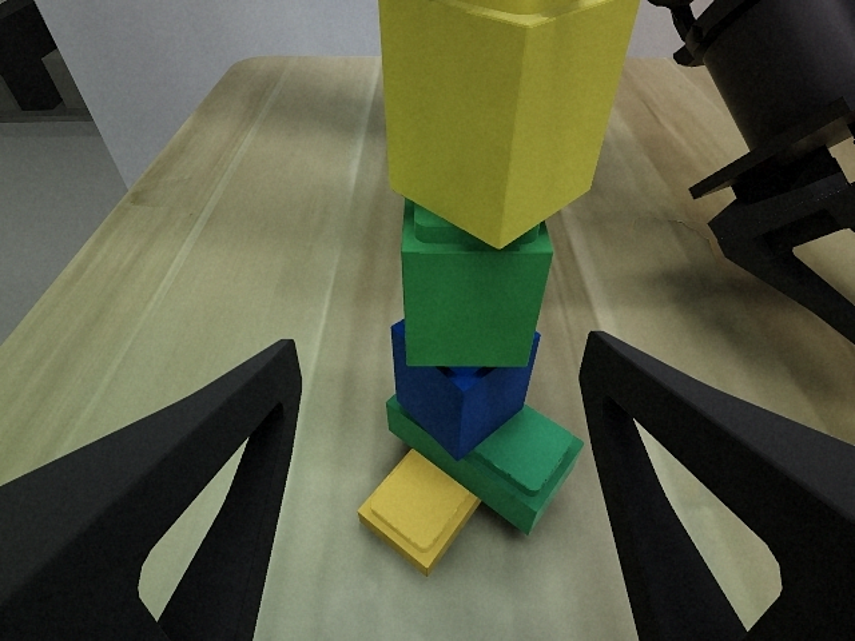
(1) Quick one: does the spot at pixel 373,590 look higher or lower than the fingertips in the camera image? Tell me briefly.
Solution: In the camera image, the spot at pixel 373,590 appears lower than the fingertips.
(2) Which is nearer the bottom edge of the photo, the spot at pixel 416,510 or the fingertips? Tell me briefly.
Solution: The spot at pixel 416,510 is nearer the bottom of the photo than the fingertips.
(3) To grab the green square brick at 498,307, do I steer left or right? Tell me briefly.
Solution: The green square brick at 498,307? right.
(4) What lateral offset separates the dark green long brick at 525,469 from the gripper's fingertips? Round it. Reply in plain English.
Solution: Roughly 0.03 m to the right for the dark green long brick at 525,469.
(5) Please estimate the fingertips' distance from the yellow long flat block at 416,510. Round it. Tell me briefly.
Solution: 0.08 m, roughly.
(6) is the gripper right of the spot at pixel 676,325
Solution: no
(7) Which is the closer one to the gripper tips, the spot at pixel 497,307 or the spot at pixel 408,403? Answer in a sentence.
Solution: The spot at pixel 497,307 is nearer.
